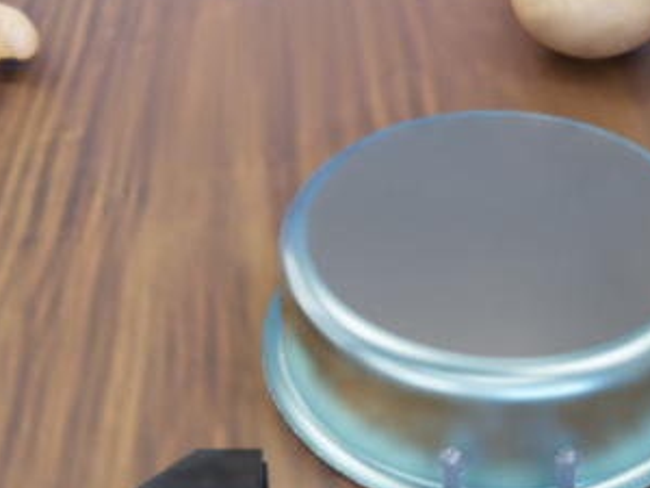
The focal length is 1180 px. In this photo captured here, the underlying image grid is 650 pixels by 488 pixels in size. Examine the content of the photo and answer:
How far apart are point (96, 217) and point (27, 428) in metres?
0.07

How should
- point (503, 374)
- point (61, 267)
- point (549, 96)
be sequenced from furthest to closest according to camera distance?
point (549, 96) > point (61, 267) > point (503, 374)

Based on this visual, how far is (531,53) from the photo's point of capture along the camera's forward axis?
0.35m

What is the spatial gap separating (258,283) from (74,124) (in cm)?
8.7

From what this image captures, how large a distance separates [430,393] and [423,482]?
0.02 meters

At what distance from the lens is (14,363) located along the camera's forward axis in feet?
0.84

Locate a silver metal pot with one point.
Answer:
(562, 337)

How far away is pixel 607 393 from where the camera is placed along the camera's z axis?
0.669 feet

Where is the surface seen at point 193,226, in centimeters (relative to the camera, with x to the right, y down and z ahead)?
(-3.1, -0.4, 28.9)

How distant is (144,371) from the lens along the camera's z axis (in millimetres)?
252

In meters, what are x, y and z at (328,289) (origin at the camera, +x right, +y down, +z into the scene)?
(0.001, 0.008, 0.221)

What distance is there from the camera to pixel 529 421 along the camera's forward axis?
8.06 inches

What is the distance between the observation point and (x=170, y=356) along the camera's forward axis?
255mm

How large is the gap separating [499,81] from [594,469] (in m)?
0.15

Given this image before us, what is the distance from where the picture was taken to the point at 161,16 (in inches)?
14.74

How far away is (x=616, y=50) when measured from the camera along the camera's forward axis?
12.88 inches

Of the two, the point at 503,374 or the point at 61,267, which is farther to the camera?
the point at 61,267

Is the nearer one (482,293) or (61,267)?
(482,293)
